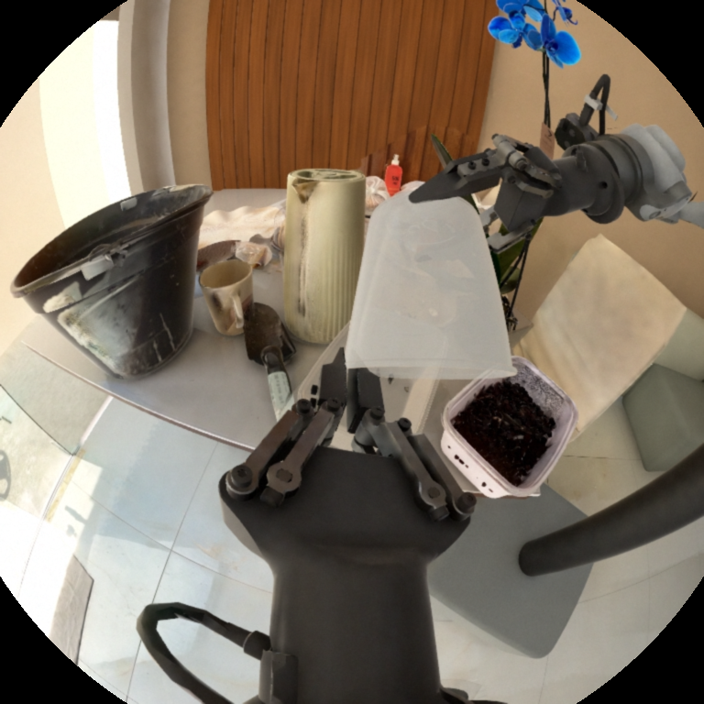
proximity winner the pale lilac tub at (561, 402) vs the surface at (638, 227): The pale lilac tub at (561, 402).
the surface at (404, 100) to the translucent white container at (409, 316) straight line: 1.208 m.
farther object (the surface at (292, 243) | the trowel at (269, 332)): The trowel at (269, 332).
